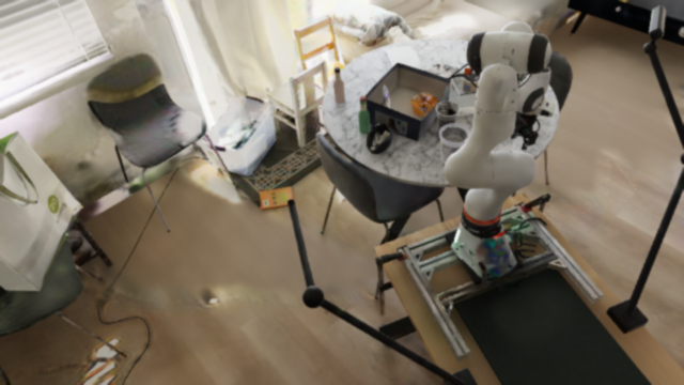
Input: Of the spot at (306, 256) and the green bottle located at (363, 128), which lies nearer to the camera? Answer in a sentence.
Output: Pretty sure it's the spot at (306, 256).
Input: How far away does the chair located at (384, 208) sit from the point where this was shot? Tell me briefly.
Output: Somewhere near 2.22 meters.
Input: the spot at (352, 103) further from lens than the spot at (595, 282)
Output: Yes
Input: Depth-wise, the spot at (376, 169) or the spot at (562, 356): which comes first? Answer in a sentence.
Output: The spot at (562, 356) is in front.
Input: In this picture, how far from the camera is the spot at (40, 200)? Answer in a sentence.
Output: It's roughly 2.07 meters from the lens.
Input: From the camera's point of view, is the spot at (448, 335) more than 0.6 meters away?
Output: Yes
